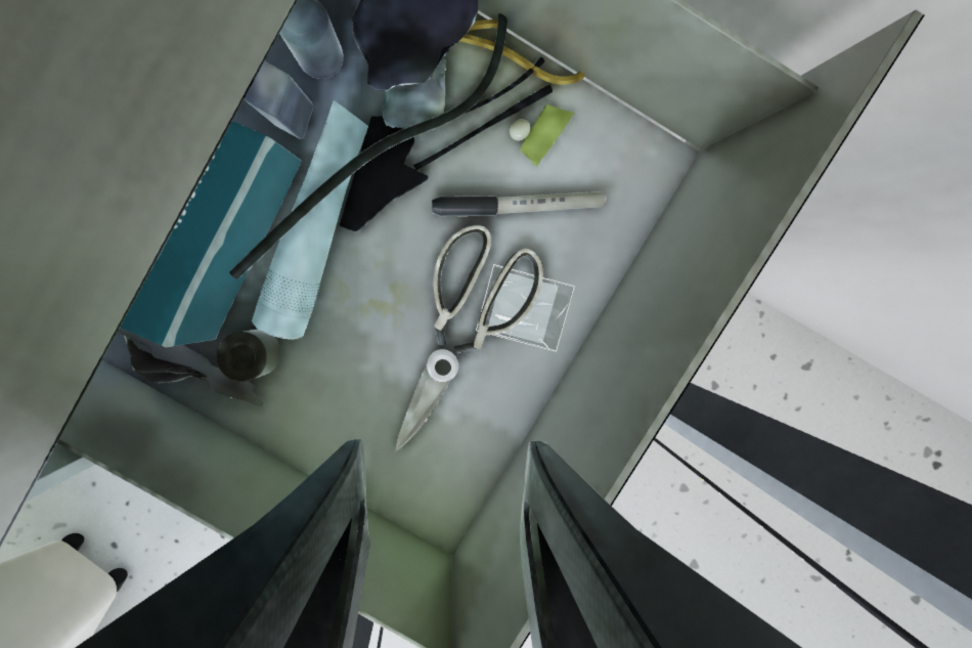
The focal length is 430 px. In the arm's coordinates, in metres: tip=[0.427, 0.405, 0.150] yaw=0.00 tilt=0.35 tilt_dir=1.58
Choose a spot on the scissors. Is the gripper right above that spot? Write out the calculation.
Scissors: at (420, 411)
Going straight down, the gripper lands at: (445, 331)
Gap right in the picture ≈ -0.019 m
Gap up in the picture ≈ -0.059 m
Picture right, in the arm's axes = (cos(yaw), sin(yaw)) = (cos(0.00), sin(0.00)) = (1.000, 0.000)
Picture up, in the arm's axes = (-sin(yaw), cos(yaw)) = (0.000, 1.000)
Move = gap right · picture right + gap up · picture up = -0.019 · (1.000, 0.000) + (-0.059) · (0.000, 1.000) = (-0.019, -0.059) m
Goal = tip + move = (0.427, 0.405) + (-0.019, -0.059) = (0.408, 0.346) m
Length of the move = √((-0.019)² + (-0.059)²) = 0.062 m
Lined up (within 0.02 m)? 0.062 ≥ 0.02, so no
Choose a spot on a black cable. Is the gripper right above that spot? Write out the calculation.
Black cable: at (382, 144)
Going straight down, the gripper lands at: (445, 331)
Gap right in the picture ≈ -0.043 m
Gap up in the picture ≈ 0.128 m
Picture right, in the arm's axes = (cos(yaw), sin(yaw)) = (cos(0.00), sin(0.00)) = (1.000, 0.000)
Picture up, in the arm's axes = (-sin(yaw), cos(yaw)) = (0.000, 1.000)
Move = gap right · picture right + gap up · picture up = -0.043 · (1.000, 0.000) + 0.128 · (0.000, 1.000) = (-0.043, 0.128) m
Goal = tip + move = (0.427, 0.405) + (-0.043, 0.128) = (0.384, 0.533) m
Length of the move = √((-0.043)² + 0.128²) = 0.135 m
Lined up (within 0.02 m)? 0.135 ≥ 0.02, so no
